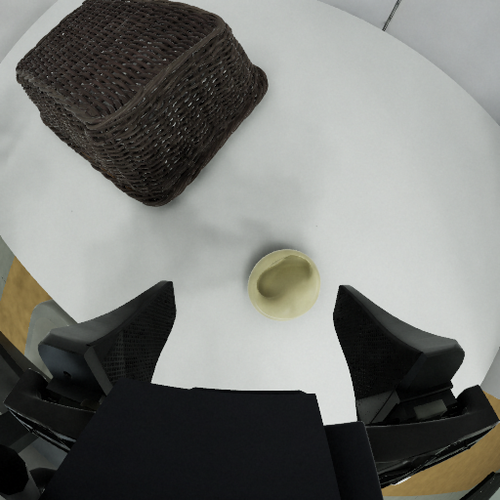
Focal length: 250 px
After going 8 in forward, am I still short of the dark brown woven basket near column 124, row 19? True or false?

False.

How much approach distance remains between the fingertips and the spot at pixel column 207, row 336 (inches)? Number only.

2.5

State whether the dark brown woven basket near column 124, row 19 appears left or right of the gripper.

left

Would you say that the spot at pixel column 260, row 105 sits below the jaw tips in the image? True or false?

False.

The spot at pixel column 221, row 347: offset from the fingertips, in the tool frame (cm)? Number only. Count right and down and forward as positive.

-3.2, 10.0, 6.0

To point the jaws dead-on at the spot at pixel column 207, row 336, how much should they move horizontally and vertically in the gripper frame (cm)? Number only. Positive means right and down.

-4.5, 9.0

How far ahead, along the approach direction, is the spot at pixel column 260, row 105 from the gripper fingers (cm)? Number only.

16.6

